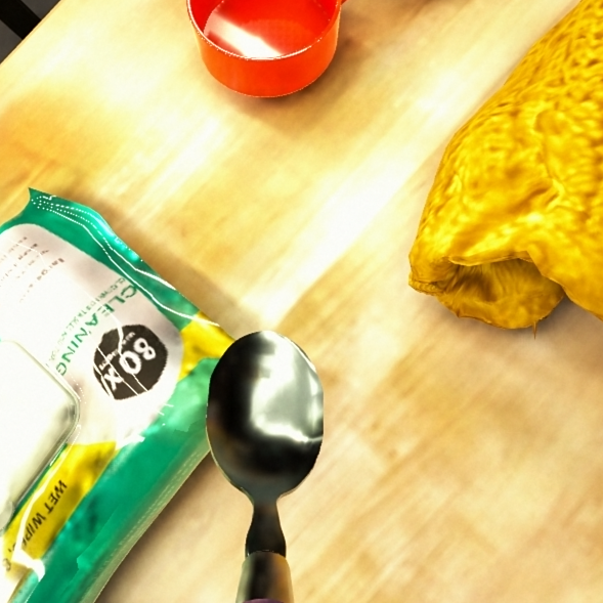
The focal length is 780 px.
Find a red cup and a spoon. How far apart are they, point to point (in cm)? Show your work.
Red cup: at (251, 39), depth ≈ 39.7 cm
Spoon: at (248, 444), depth ≈ 20.9 cm
Gap across the image ≈ 14.9 cm
Depth gap = 39.7 - 20.9 = 18.8 cm
Straight-line distance = sqrt(gap across the image^2 + depth gap^2) = sqrt(14.9^2 + 18.8^2) = 24.0 cm
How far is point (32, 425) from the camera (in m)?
0.332
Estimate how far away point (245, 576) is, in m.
0.163
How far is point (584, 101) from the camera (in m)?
0.271
